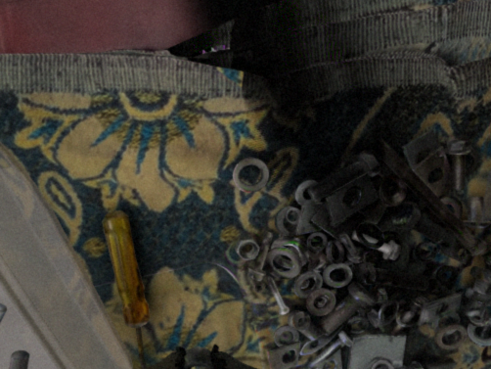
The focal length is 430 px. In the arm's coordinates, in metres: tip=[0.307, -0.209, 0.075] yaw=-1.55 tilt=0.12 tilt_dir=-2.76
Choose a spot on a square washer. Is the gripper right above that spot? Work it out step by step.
Square washer: pixel (333, 205)
Going straight down, the gripper lands at: (187, 252)
Error right in the image ≈ 0.097 m
Error up in the image ≈ 0.037 m
Image right, in the arm's axes = (cos(yaw), sin(yaw)) = (cos(-1.55), sin(-1.55)) = (0.021, -1.000)
Image up, in the arm's axes = (-sin(yaw), cos(yaw)) = (1.000, 0.021)
Move = error right × image right + error up × image up = 0.097 × (0.021, -1.000) + 0.037 × (1.000, 0.021) = (0.039, -0.096) m
Goal = tip + move = (0.307, -0.209) + (0.039, -0.096) = (0.346, -0.305) m
Distance to move = √(0.039² + (-0.096)²) = 0.104 m
Lined up (within 0.02 m)? 0.104 ≥ 0.02, so no
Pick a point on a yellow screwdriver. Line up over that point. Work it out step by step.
Yellow screwdriver: pixel (128, 262)
Going straight down, the gripper lands at: (187, 252)
Error right in the image ≈ -0.040 m
Error up in the image ≈ 0.001 m
Image right, in the arm's axes = (cos(yaw), sin(yaw)) = (cos(-1.55), sin(-1.55)) = (0.021, -1.000)
Image up, in the arm's axes = (-sin(yaw), cos(yaw)) = (1.000, 0.021)
Move = error right × image right + error up × image up = -0.040 × (0.021, -1.000) + 0.001 × (1.000, 0.021) = (0.000, 0.040) m
Goal = tip + move = (0.307, -0.209) + (0.000, 0.040) = (0.307, -0.169) m
Distance to move = √(0.000² + 0.040²) = 0.040 m
Already lined up (within 0.02 m)? 0.040 ≥ 0.02, so no
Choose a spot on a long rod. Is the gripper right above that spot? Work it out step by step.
Long rod: pixel (413, 179)
Going straight down, the gripper lands at: (187, 252)
Error right in the image ≈ 0.148 m
Error up in the image ≈ 0.054 m
Image right, in the arm's axes = (cos(yaw), sin(yaw)) = (cos(-1.55), sin(-1.55)) = (0.021, -1.000)
Image up, in the arm's axes = (-sin(yaw), cos(yaw)) = (1.000, 0.021)
Move = error right × image right + error up × image up = 0.148 × (0.021, -1.000) + 0.054 × (1.000, 0.021) = (0.057, -0.147) m
Goal = tip + move = (0.307, -0.209) + (0.057, -0.147) = (0.364, -0.356) m
Distance to move = √(0.057² + (-0.147)²) = 0.158 m
Lined up (within 0.02 m)? 0.158 ≥ 0.02, so no
